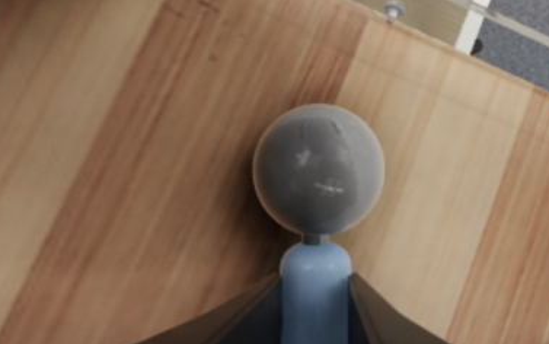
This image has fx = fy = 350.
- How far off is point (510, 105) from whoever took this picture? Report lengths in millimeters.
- Seen from the camera, point (510, 105) lies at a depth of 102mm.
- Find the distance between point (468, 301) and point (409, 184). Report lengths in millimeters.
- The distance separating point (468, 301) and point (409, 184) is roughly 41mm.
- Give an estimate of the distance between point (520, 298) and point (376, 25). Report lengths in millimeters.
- The real-world distance between point (520, 298) and point (376, 25) is approximately 100mm.
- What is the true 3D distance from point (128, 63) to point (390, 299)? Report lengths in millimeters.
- Measured point to point, point (128, 63) and point (390, 299) are 108mm apart.
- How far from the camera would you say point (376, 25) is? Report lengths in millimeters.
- The distance between the lens and point (376, 25) is 104mm.
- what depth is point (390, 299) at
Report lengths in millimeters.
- The distance from the camera to point (390, 299) is 109mm.
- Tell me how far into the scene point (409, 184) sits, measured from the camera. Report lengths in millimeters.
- The range from the camera to point (409, 184) is 106mm.
